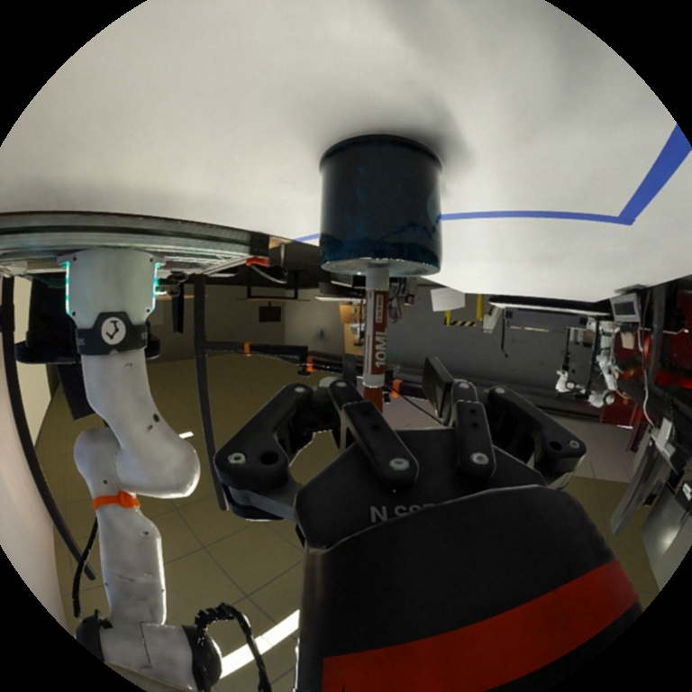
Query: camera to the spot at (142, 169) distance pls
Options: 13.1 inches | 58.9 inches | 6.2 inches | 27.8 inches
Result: 6.2 inches
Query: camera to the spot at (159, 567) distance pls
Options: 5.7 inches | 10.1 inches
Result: 10.1 inches
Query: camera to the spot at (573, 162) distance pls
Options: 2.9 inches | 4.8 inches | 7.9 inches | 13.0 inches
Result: 4.8 inches
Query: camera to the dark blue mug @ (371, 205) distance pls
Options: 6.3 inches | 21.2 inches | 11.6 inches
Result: 6.3 inches
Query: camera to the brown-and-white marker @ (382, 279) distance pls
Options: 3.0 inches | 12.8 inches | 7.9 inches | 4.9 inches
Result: 7.9 inches
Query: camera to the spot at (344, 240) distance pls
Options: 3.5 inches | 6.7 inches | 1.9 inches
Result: 6.7 inches
